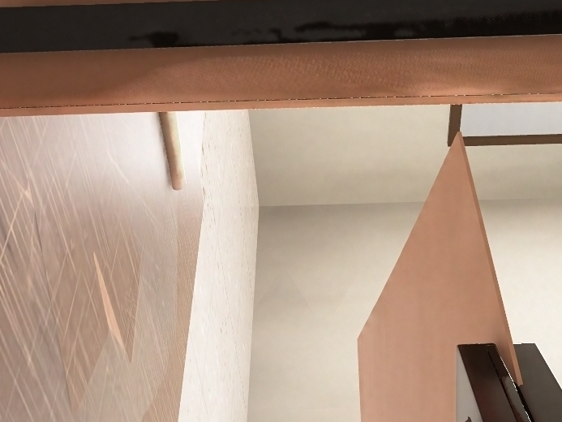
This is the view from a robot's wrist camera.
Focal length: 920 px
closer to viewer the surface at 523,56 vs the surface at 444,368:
The surface at 444,368
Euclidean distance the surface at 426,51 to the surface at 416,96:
3 cm
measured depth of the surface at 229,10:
62 cm
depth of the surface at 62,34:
63 cm
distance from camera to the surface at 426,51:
63 cm
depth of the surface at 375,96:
64 cm
